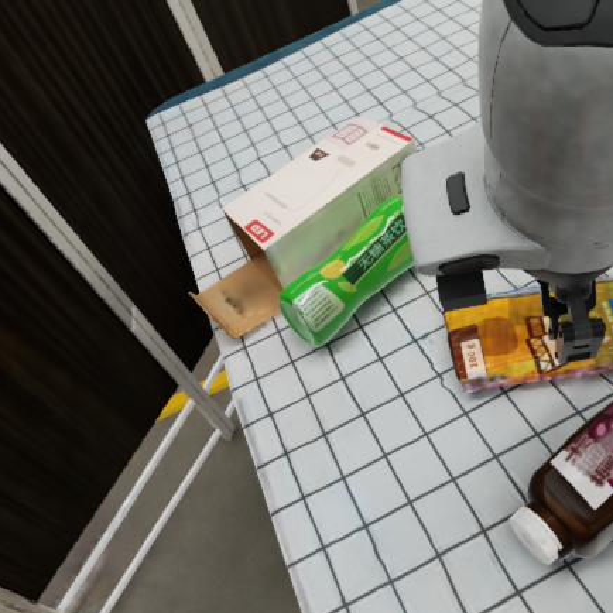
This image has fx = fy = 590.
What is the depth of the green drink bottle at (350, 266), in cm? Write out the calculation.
Real span ≈ 5.8 cm
Edges: (336, 250), (375, 293)
Span in the image = √((375 − 336)² + (293 − 250)²) = 58 px
Distance = focal length × real span ÷ span in the image = 590 × 5.8 ÷ 58 = 59.0 cm
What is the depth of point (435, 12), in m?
0.988
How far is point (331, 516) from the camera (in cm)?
47.7
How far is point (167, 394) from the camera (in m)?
1.263
